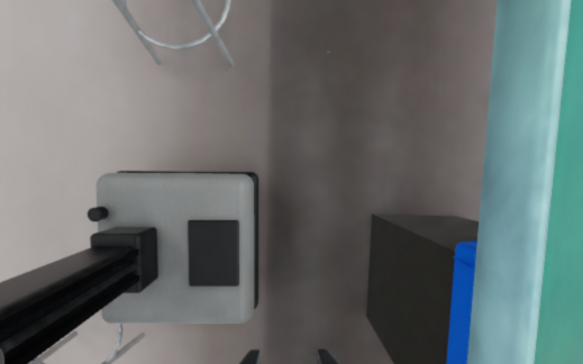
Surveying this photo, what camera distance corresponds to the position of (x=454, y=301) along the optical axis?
1.361 ft

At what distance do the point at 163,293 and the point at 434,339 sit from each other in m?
0.725

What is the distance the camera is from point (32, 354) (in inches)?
11.82

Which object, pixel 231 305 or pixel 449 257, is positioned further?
pixel 231 305

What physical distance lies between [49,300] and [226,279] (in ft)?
1.221

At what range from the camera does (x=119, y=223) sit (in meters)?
0.619

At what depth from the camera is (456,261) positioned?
1.363 ft

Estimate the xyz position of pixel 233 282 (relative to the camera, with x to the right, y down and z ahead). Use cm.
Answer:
(-18.0, 31.0, 63.1)

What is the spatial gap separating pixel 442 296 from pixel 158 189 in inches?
30.14

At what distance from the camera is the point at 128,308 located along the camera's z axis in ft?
2.053

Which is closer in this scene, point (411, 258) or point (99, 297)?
point (99, 297)

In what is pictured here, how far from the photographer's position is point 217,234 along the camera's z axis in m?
0.626

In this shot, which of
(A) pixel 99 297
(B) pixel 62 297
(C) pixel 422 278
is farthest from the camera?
(C) pixel 422 278

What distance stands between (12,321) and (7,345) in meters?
0.029

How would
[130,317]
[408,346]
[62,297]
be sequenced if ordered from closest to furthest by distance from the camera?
[62,297] → [408,346] → [130,317]

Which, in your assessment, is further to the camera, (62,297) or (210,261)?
(210,261)

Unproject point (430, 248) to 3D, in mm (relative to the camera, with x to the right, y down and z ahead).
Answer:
(323, 165, 514)

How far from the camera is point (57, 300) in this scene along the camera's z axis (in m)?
0.339

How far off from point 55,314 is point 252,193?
45.5cm

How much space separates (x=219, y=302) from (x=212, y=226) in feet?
0.778

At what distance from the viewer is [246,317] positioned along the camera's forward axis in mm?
651

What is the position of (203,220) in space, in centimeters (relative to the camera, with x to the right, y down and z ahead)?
(-26.3, 12.4, 62.5)

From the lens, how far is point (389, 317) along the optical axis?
687mm
